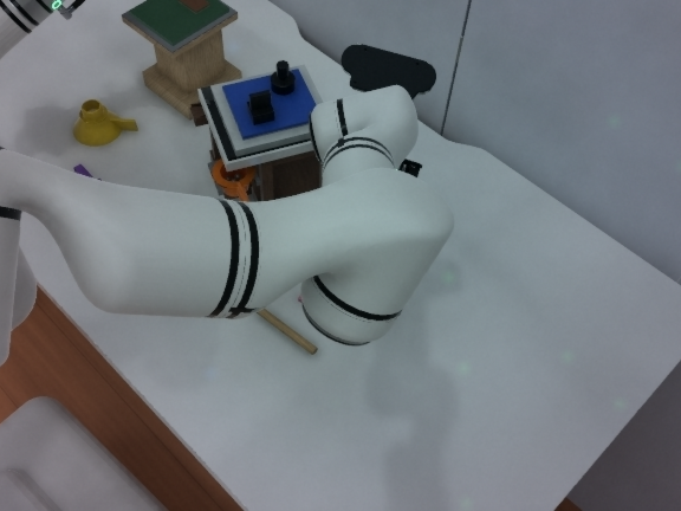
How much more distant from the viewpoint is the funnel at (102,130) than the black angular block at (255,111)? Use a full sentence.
The offset in depth of the funnel at (102,130) relative to the black angular block at (255,111) is 6.7 inches.
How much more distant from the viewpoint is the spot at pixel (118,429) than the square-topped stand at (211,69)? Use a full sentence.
The offset in depth of the spot at pixel (118,429) relative to the square-topped stand at (211,69) is 19.6 inches.
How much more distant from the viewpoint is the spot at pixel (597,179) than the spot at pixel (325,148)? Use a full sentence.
The offset in depth of the spot at pixel (597,179) relative to the spot at pixel (325,148) is 14.7 inches.
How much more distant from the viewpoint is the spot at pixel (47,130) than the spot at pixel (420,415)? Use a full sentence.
The offset in depth of the spot at pixel (47,130) relative to the spot at pixel (420,415) is 9.2 inches.
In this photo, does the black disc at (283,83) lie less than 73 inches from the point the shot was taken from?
Yes
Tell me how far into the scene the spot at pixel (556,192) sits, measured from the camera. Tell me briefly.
The spot at pixel (556,192) sits 43.8 inches from the camera.
